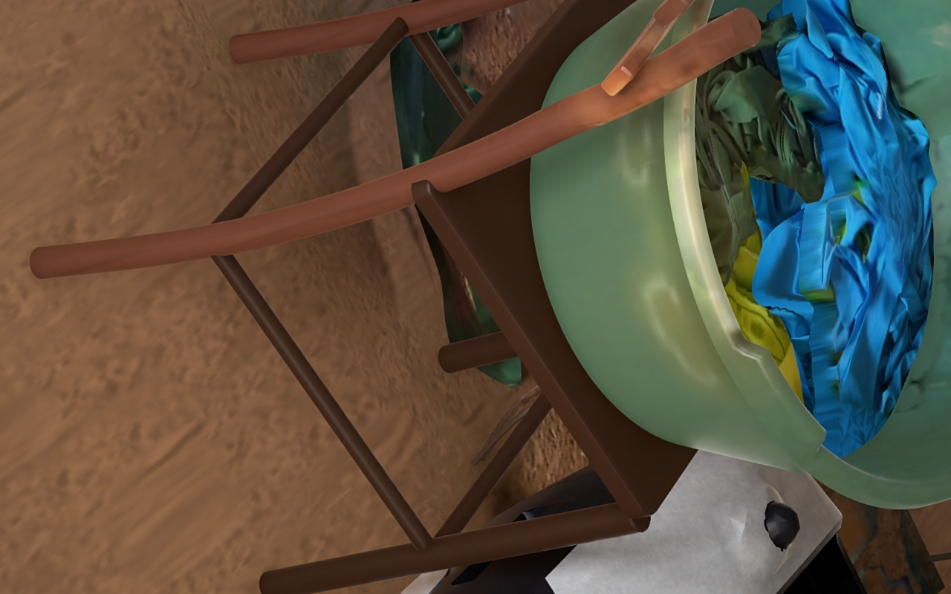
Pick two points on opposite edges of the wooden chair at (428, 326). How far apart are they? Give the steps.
Physical span ≈ 54.9 cm
Opposite edges: (370, 12), (472, 564)
Span in pixels = √((472 - 370)² + (564 - 12)²) = 561 px
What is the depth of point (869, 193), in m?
2.962
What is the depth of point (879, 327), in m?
2.957
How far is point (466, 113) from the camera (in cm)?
321.3
